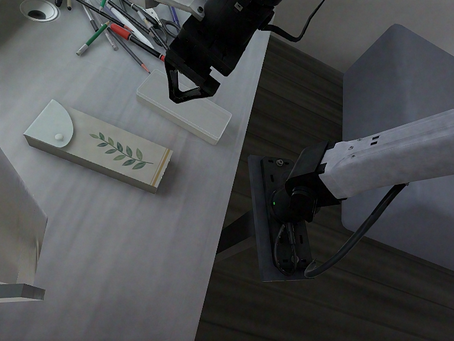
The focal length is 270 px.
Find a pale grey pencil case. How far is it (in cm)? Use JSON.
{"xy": [191, 116], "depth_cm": 49.0}
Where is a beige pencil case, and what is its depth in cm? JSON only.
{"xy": [66, 132], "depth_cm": 39.1}
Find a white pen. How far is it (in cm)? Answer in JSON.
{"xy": [145, 41], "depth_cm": 54.7}
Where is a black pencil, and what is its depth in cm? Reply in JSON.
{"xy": [146, 31], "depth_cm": 55.6}
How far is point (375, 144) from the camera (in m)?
0.305
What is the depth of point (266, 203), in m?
0.483
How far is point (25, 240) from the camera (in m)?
0.192
